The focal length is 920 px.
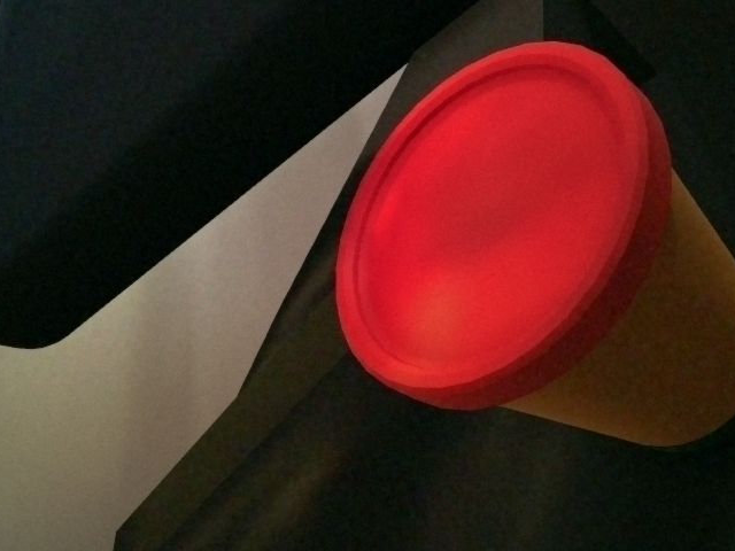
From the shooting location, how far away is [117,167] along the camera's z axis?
416 mm

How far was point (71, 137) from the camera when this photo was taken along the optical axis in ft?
1.496

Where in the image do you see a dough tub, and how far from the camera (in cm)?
[574, 208], 13.9 cm

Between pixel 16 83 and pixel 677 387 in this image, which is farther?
pixel 16 83

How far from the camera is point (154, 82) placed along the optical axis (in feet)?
1.352

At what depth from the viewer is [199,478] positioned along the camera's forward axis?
0.330m

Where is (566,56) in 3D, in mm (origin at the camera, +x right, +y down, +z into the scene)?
(32, -35, 149)

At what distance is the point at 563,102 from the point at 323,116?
0.260 m

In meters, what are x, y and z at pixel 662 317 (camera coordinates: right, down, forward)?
(0.046, 0.007, 0.143)

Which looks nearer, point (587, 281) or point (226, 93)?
point (587, 281)

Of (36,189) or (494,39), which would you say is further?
(36,189)

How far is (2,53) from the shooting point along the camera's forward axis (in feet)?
2.012

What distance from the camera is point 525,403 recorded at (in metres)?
0.151

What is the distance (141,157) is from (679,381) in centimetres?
30.4

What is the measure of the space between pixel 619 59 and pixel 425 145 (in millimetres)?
215

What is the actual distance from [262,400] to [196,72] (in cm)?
14.8

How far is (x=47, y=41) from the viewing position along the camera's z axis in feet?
1.782

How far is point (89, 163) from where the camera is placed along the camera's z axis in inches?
16.94
